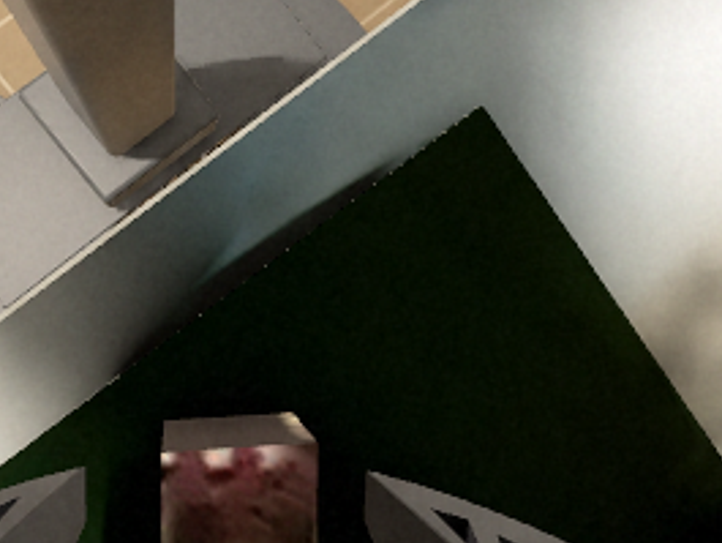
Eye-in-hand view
What distance is the small block located at x=224, y=536 from the camera at? Round it. Answer: 0.11 m
How far from the camera would you say the spot at x=598, y=296 is? Round it. Answer: 0.16 m
Is the camera more than 0.073 m away from the spot at x=385, y=334? Answer: yes
What's the camera depth reading for the spot at x=151, y=189? Round it. Answer: 0.84 m
depth of the spot at x=197, y=380
Round it. Answer: 0.13 m
Let me know the depth of the spot at x=622, y=315. Round it. Answer: 0.16 m
